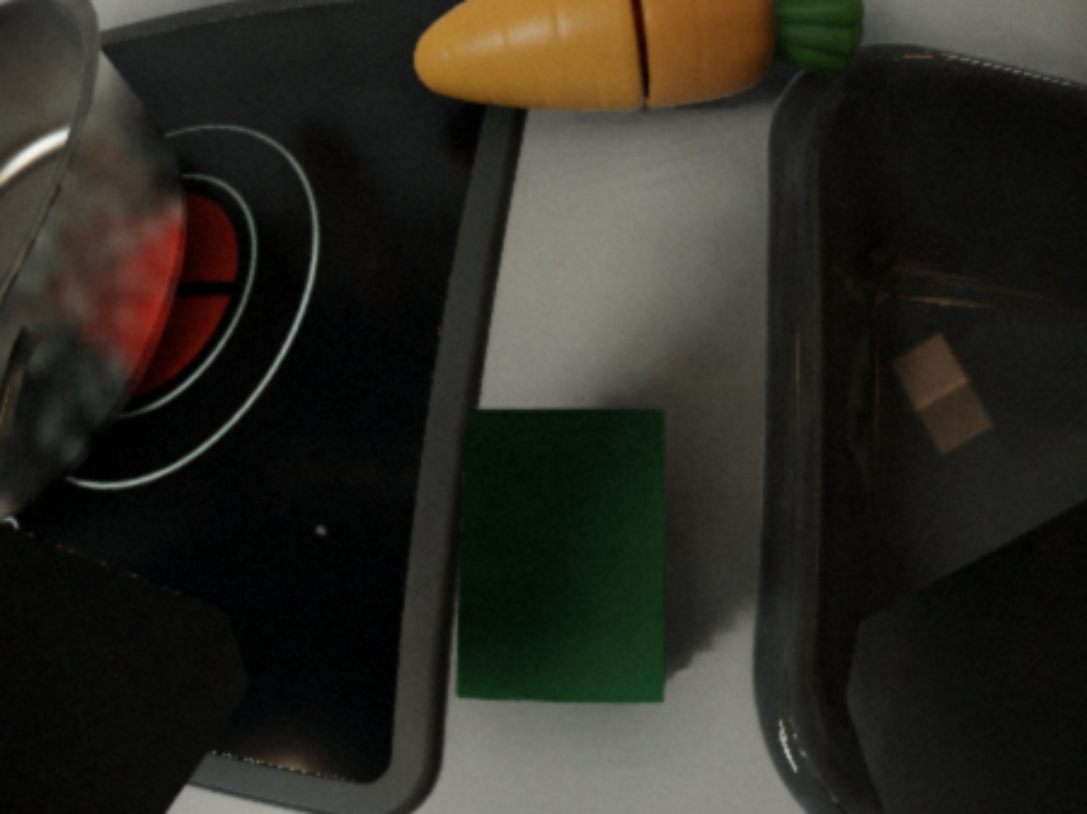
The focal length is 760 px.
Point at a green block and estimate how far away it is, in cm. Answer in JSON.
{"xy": [582, 592], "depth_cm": 9.6}
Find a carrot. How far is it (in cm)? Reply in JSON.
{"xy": [485, 54], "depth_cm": 12.7}
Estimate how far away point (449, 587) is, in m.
0.131
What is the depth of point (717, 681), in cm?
12.9
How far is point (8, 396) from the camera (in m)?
0.094
